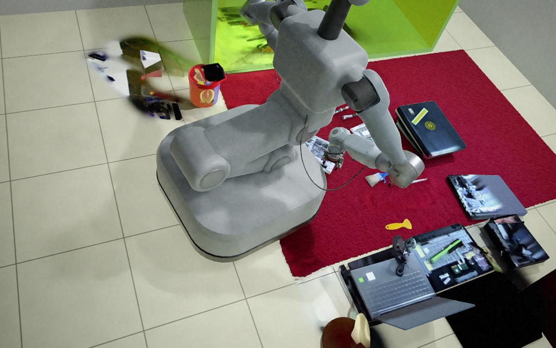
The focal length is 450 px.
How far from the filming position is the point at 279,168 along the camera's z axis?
1779mm

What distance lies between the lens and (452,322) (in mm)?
1811

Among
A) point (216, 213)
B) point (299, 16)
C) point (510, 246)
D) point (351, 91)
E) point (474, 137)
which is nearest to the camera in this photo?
point (351, 91)

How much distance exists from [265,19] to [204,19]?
0.670m

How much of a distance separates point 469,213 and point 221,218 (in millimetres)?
1234

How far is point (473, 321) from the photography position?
5.999 feet

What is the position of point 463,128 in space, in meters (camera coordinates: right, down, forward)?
(1.051, -0.256, 2.519)

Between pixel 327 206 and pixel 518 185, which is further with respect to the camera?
pixel 518 185

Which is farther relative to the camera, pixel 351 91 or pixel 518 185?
pixel 518 185

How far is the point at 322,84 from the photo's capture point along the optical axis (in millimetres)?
1432

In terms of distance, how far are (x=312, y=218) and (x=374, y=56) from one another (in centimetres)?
134.7

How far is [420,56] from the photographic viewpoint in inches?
112.29

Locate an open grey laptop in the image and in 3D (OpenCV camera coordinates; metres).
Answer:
[382,303], at (0.416, 0.515, 1.774)

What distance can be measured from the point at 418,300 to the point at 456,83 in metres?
1.521

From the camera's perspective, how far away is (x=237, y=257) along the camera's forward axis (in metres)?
1.724

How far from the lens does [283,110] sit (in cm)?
167.0

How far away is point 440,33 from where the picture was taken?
2803 mm

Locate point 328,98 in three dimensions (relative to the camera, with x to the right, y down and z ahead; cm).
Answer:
(16.7, -25.2, 148.2)
